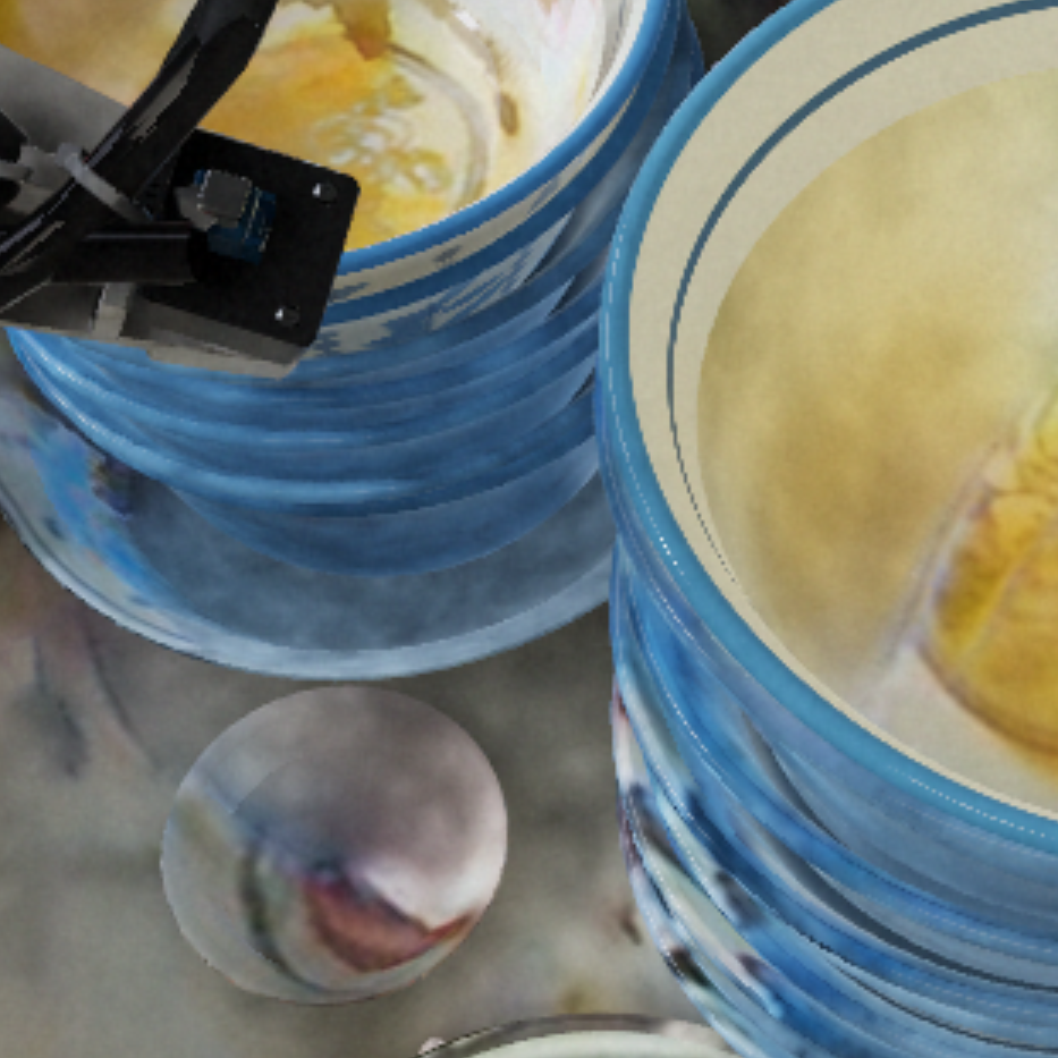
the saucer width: 99 millimeters
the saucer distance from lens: 730 millimeters
